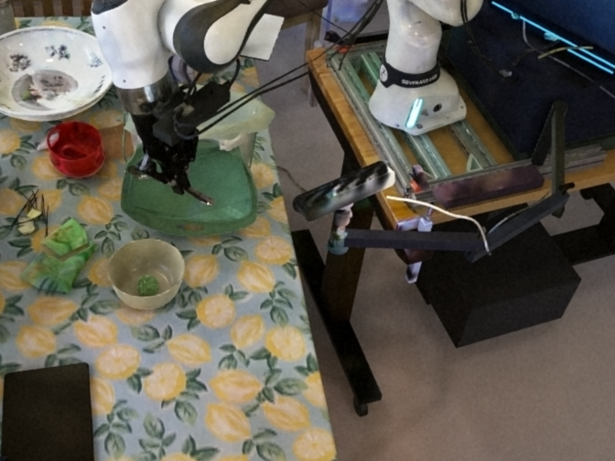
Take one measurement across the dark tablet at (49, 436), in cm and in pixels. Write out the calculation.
True size: about 15.1 cm
Opposite edges: (0, 439), (93, 435)
Size in pixels = sqrt((93 - 0)^2 + (439 - 435)^2) = 93 px
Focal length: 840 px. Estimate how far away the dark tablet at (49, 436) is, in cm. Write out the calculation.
Distance from the camera = focal length * true size / size in pixels = 840 * 15.1 / 93 = 136.4 cm
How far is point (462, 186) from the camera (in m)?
1.756
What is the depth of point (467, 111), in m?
2.000
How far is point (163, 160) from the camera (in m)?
1.358
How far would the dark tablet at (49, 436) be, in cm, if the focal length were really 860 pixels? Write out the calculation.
Distance from the camera = focal length * true size / size in pixels = 860 * 15.1 / 93 = 139.6 cm
